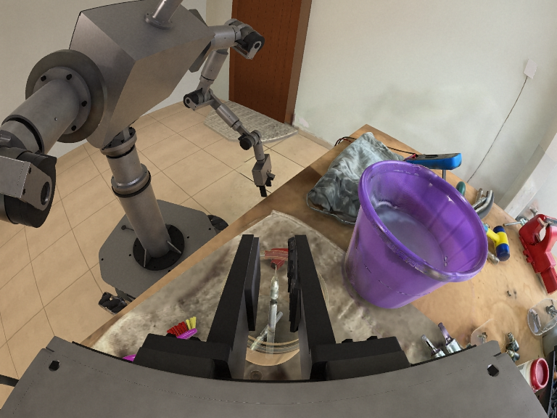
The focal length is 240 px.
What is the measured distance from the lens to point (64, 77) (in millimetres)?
222

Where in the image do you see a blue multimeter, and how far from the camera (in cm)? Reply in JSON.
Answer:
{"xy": [442, 163], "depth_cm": 41.2}

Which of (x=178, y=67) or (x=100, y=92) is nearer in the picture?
(x=100, y=92)

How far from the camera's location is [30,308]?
861mm

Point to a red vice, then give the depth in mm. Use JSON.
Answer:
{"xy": [545, 256], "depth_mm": 316}

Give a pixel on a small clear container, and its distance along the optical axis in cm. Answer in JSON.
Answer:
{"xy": [531, 315], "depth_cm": 25.2}

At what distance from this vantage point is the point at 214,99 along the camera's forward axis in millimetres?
923

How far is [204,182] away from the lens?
177.0cm

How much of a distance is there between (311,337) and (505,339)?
45.2 cm

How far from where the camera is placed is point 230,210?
1.61m

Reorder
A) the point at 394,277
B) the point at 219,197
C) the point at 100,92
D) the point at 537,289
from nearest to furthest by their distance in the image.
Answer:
the point at 394,277, the point at 100,92, the point at 537,289, the point at 219,197

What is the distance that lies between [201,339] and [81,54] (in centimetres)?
42.7

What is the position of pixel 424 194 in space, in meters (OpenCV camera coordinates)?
(0.207, -0.021, 0.303)

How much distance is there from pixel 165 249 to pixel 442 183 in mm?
993

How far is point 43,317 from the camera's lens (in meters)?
0.86

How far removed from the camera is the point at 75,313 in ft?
3.11

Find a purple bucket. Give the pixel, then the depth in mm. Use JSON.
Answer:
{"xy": [422, 249], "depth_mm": 284}

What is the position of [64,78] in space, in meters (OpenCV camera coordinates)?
(-0.317, -0.194, 0.223)

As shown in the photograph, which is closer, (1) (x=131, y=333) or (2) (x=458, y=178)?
(1) (x=131, y=333)

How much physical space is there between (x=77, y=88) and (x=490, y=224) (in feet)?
2.83

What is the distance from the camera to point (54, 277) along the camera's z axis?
3.435ft
